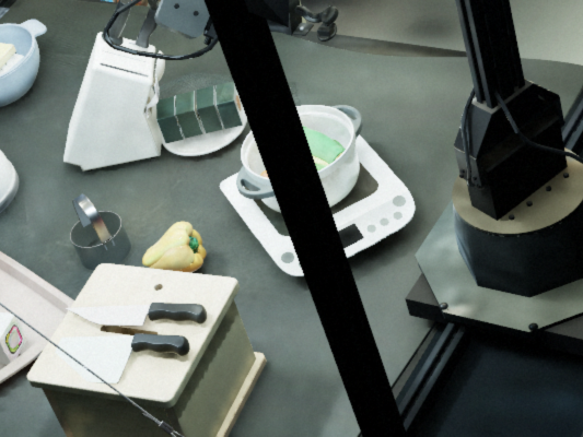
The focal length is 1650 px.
dist point (401, 316) to point (206, 325) in cm?
Answer: Somewhere around 21 centimetres.
does the green sushi slice at (170, 120) exceed 270 centimetres in distance from the camera
Answer: No
Estimate the camera's range to point (566, 369). (in cm)
Answer: Looks like 146 centimetres.
Which has the lower depth value, point (206, 325) or point (44, 48)?
Answer: Should be point (206, 325).
Depth estimate for point (414, 117), please. (in cm)
Answer: Somewhere near 178 centimetres.
